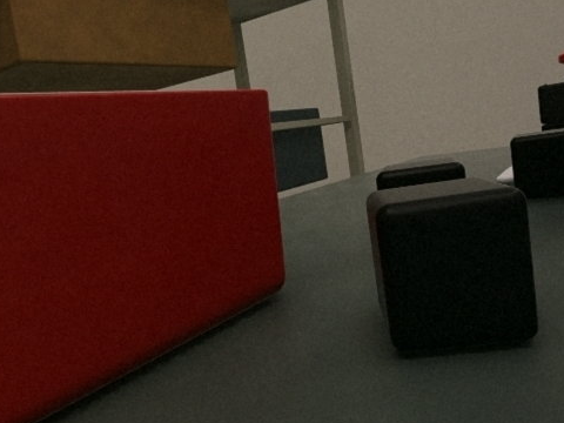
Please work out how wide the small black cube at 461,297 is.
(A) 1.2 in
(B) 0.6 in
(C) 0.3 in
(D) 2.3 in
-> (A) 1.2 in
